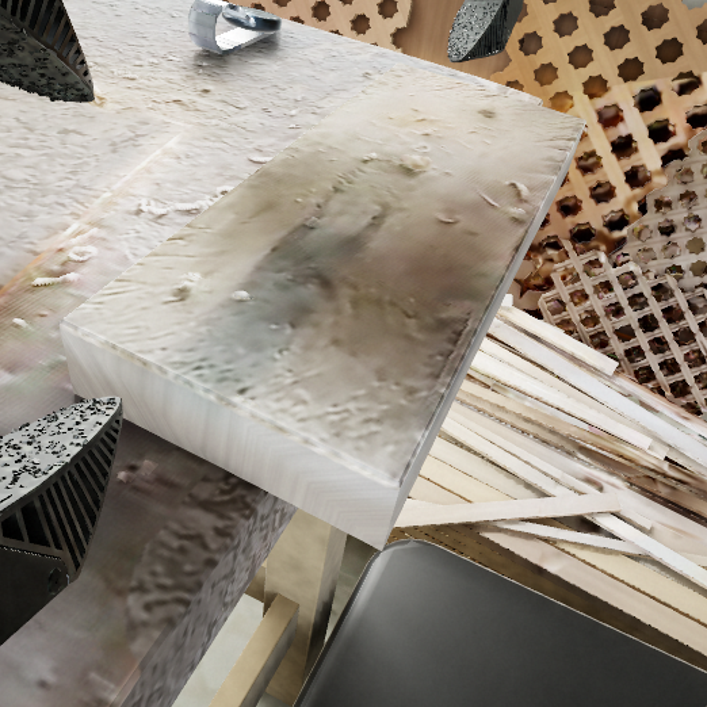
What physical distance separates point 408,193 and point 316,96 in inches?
7.18

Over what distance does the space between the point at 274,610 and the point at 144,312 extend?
26.07 inches

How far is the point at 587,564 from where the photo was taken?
1004 millimetres

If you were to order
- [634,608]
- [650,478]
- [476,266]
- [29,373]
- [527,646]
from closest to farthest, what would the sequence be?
[29,373] < [476,266] < [527,646] < [634,608] < [650,478]

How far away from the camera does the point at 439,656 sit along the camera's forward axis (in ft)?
2.54

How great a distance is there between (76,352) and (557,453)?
1044 millimetres

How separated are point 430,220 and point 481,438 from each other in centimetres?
87.3

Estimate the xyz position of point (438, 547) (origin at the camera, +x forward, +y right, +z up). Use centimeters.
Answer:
(88.2, 10.9, -25.0)

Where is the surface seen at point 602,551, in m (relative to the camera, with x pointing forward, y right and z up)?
(1.017, 0.371, -0.296)

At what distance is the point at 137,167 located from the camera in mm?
355

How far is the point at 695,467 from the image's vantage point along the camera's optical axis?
1117mm

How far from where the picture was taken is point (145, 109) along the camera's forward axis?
1.329 feet

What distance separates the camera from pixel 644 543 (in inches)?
40.22

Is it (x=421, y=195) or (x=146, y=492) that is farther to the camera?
(x=421, y=195)

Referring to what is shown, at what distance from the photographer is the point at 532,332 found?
1255 millimetres

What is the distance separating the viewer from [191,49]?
48.2cm

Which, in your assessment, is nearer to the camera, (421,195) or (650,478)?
(421,195)
